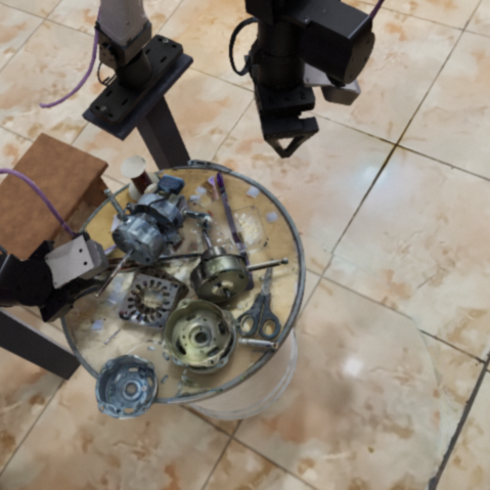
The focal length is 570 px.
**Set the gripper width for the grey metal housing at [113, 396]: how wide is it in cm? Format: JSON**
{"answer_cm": 9.2}

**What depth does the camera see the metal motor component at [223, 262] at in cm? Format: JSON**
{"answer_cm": 78.0}

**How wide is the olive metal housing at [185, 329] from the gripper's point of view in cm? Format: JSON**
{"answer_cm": 9.1}

